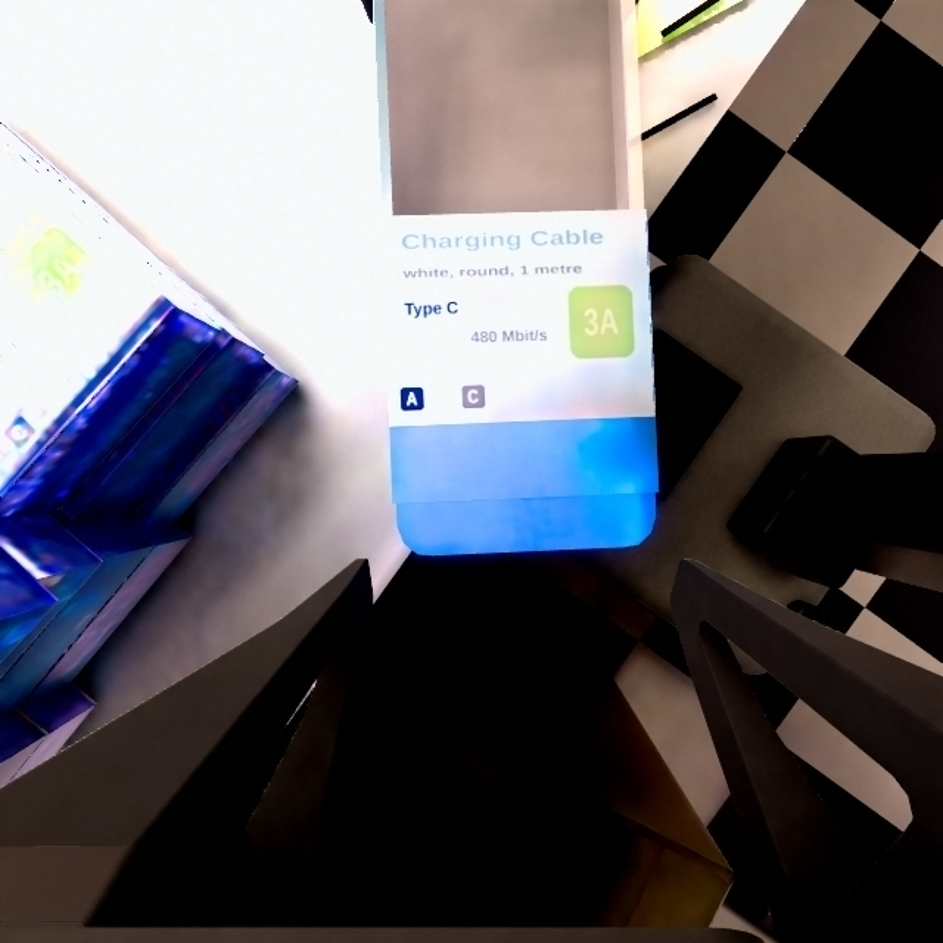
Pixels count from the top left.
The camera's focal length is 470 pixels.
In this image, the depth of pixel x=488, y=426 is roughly 12 centimetres.
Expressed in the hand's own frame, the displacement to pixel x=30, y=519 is 13 centimetres left, 1 centimetre up and 2 centimetres forward.
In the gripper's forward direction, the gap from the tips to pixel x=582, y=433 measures 2 centimetres.
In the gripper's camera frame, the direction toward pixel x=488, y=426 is up.
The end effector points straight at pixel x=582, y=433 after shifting 2 centimetres right and 3 centimetres up.
